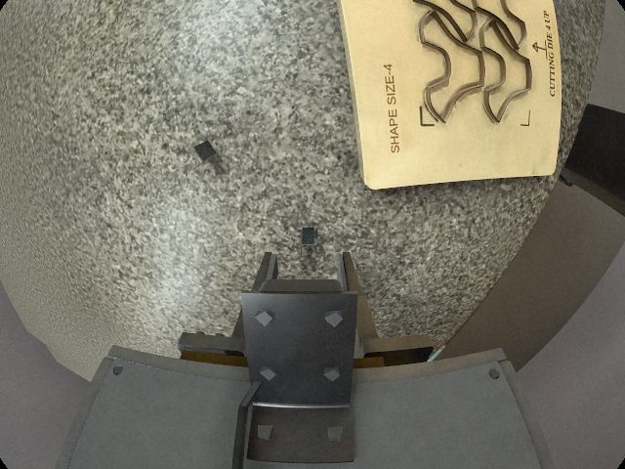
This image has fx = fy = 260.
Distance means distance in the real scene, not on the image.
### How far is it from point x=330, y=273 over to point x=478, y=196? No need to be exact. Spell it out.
fourteen centimetres

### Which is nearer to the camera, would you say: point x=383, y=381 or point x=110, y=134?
point x=383, y=381

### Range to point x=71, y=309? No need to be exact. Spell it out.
twenty-eight centimetres

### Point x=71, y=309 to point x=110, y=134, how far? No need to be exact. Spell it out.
thirty-one centimetres

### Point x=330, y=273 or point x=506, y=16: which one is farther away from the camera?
point x=330, y=273

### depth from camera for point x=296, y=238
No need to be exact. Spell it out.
twenty-one centimetres

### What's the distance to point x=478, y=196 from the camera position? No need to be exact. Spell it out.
nineteen centimetres

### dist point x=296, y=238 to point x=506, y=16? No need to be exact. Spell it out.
twenty-three centimetres

